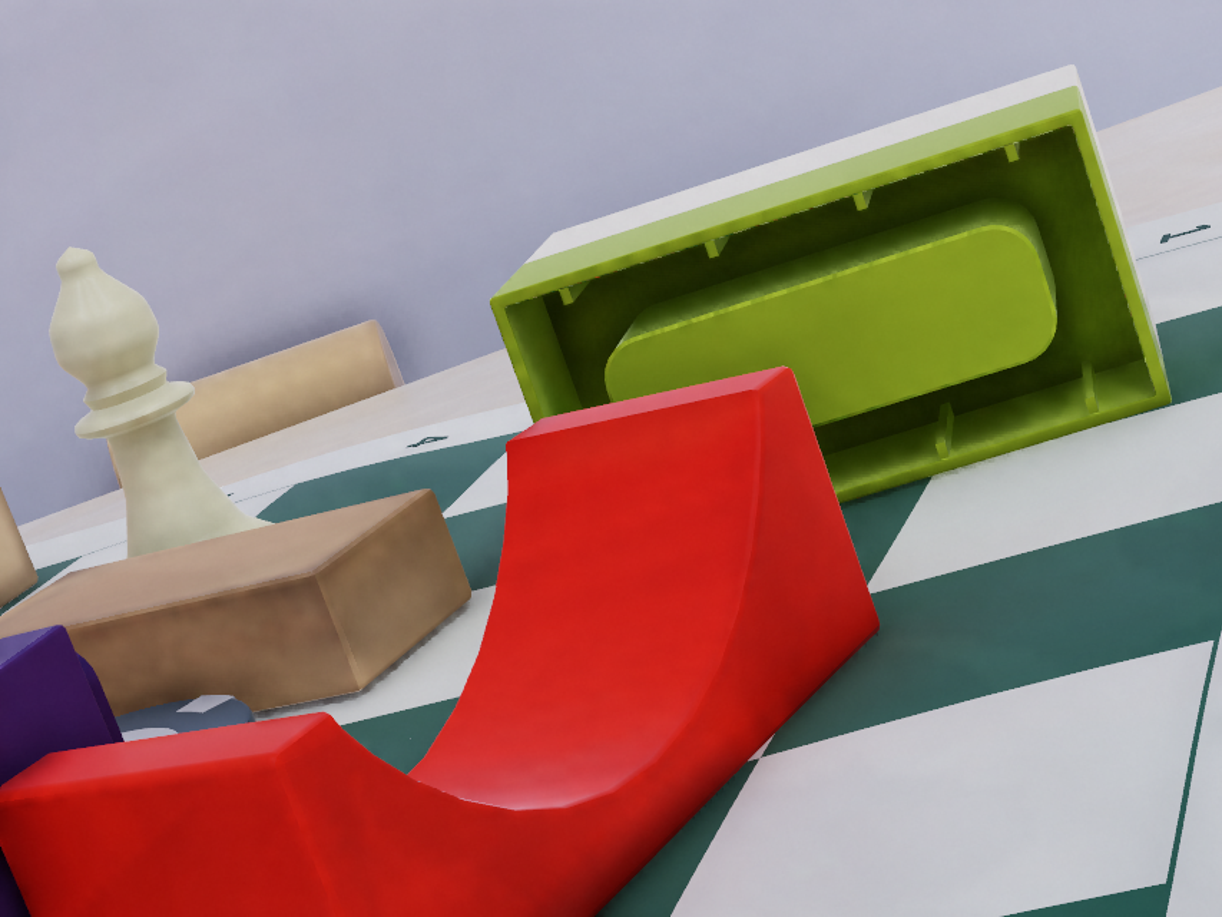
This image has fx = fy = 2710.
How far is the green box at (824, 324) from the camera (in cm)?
29.0
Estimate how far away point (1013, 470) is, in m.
0.273
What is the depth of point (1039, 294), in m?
0.275
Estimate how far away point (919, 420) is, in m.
0.297
